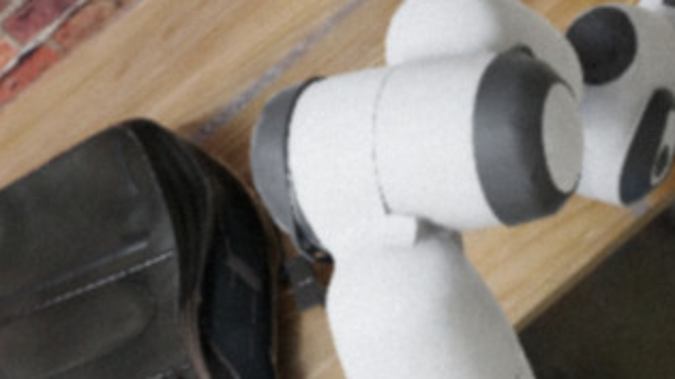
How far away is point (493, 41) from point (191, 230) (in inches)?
26.68

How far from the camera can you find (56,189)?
1.494 meters

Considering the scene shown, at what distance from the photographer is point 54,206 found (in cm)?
149.9

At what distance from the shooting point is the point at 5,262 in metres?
1.527

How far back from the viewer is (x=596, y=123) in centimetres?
110.9

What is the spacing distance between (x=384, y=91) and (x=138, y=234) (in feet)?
2.346

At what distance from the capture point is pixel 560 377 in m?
2.256

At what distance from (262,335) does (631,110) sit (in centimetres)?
52.4

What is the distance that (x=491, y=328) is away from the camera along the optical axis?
78.7 centimetres

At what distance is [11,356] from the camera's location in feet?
4.821

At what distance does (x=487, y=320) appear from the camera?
78.4 cm

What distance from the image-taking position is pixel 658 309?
2234 mm

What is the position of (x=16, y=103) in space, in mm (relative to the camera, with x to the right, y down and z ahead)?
(-438, -118, 1811)

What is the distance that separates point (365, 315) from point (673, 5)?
584 mm

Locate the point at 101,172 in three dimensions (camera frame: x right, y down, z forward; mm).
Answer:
(-262, -20, 1471)

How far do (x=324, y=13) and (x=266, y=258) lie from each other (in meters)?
0.359

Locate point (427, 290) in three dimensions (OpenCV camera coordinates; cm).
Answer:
(5.3, 5.9, 75.8)
